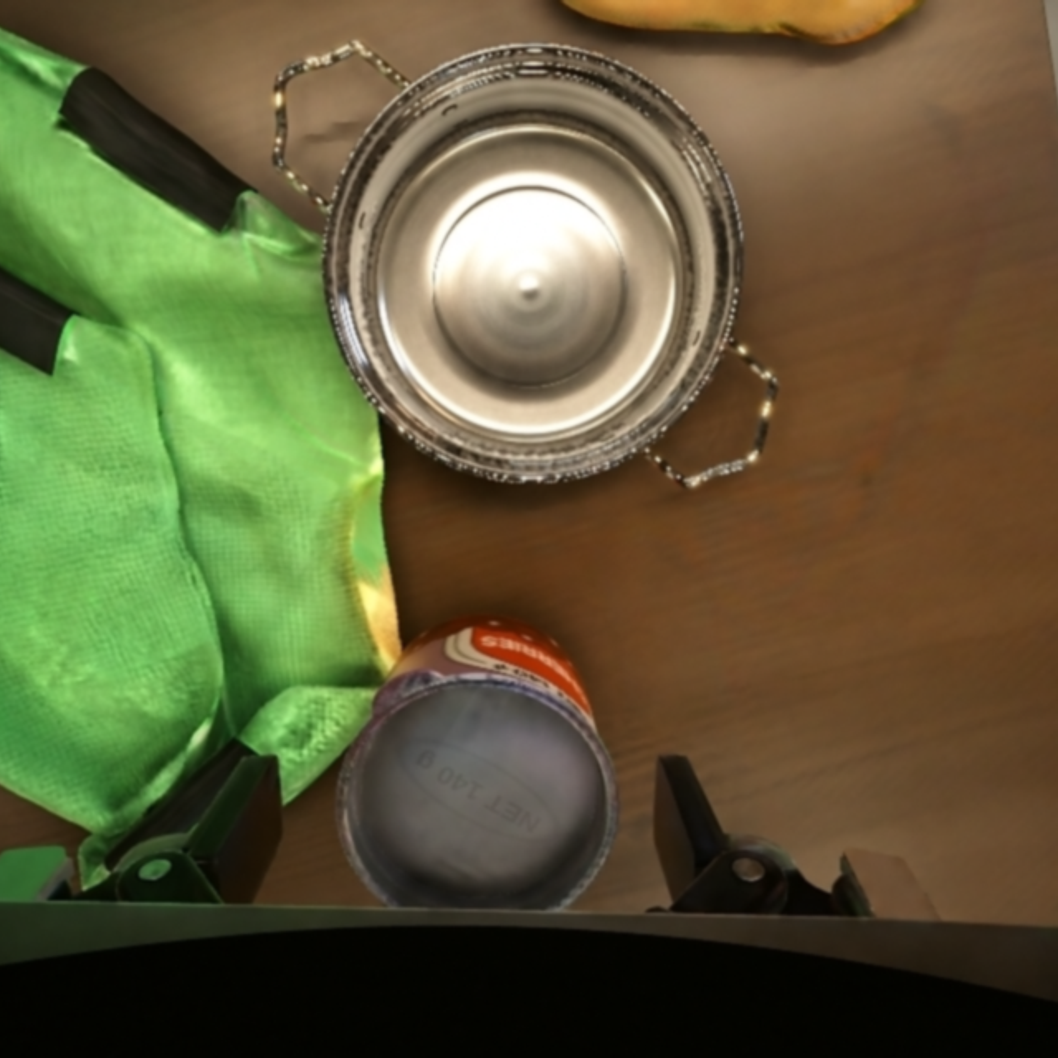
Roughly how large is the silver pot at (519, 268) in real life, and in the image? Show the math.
Physical size: about 10.1 cm
Edges: (521, 482), (528, 43)
Apparent size = sqrt((528 - 521)^2 + (482 - 43)^2) = 439 px
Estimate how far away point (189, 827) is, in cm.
22.0
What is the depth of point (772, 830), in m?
0.242
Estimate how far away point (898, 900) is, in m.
0.116
